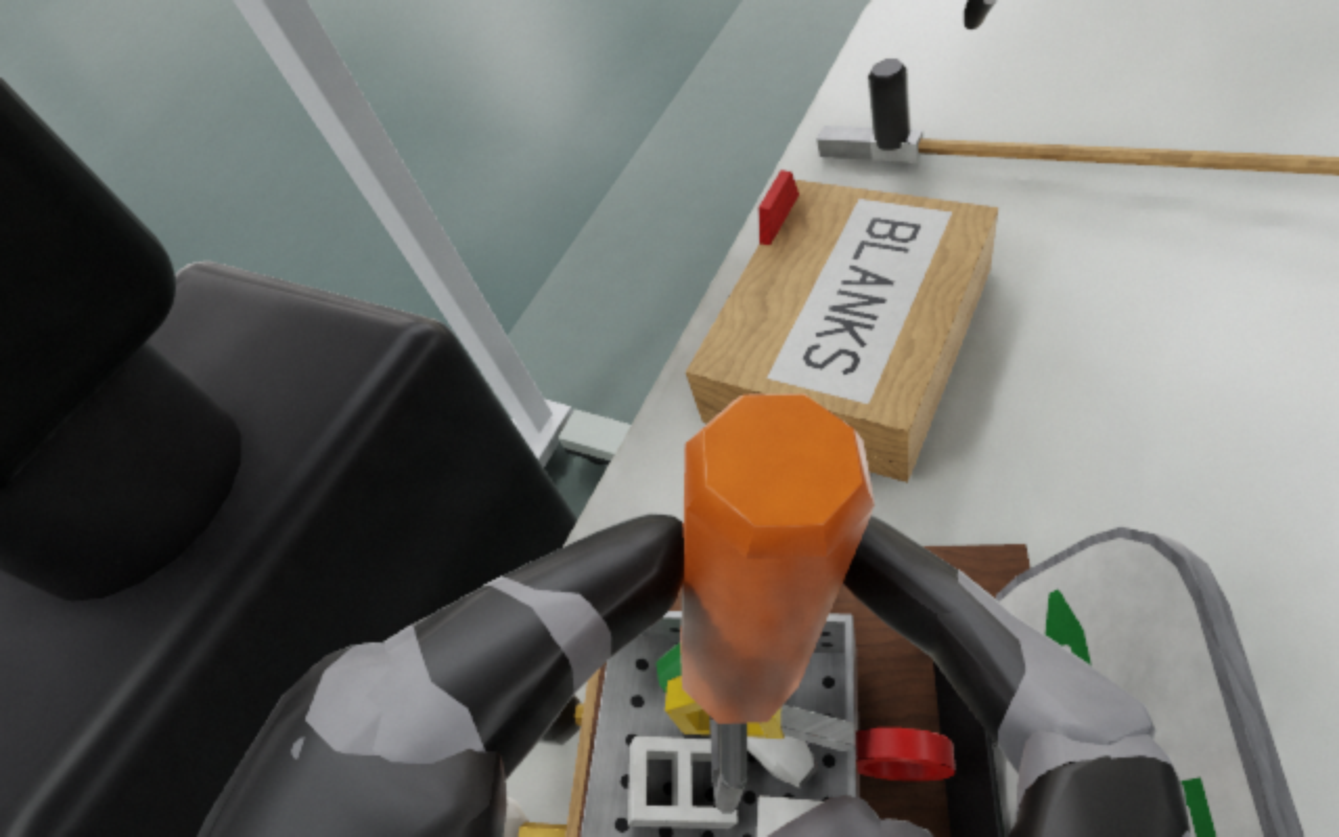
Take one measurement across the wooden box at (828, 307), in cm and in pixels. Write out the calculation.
Real size ≈ 12.0 cm
Edge pixels: (742, 274), (955, 356)
Size in the image = √((955 - 742)² + (356 - 274)²) = 228 px
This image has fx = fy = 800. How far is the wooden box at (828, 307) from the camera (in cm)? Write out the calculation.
Depth = focal length · real size / size in the image = 800 · 12.0 / 228 = 42.1 cm
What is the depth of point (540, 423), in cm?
146.7
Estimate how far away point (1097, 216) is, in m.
0.470
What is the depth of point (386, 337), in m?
0.552
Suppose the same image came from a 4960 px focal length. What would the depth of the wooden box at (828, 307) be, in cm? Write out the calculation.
Depth = focal length · real size / size in the image = 4960 · 12.0 / 228 = 261.1 cm
